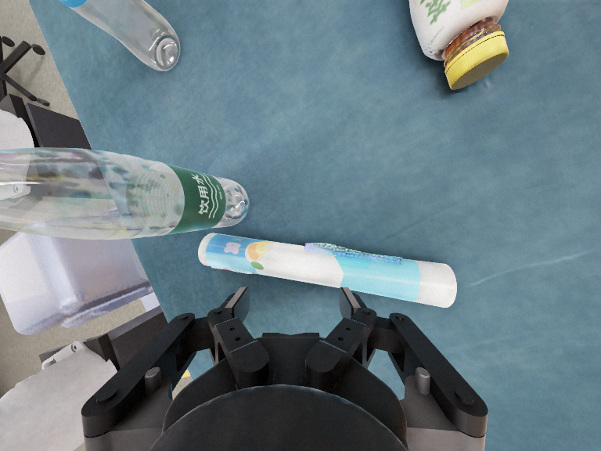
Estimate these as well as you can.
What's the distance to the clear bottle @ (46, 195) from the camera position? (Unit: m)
It's roughly 0.090m from the lens.
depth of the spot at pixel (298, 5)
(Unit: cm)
The spot at pixel (298, 5) sits about 23.2cm away.
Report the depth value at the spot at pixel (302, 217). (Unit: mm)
Somewhere near 253mm.
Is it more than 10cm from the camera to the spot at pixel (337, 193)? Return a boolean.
True
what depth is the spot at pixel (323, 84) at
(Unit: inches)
About 9.1in from the camera.
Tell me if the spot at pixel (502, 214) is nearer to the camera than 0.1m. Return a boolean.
False
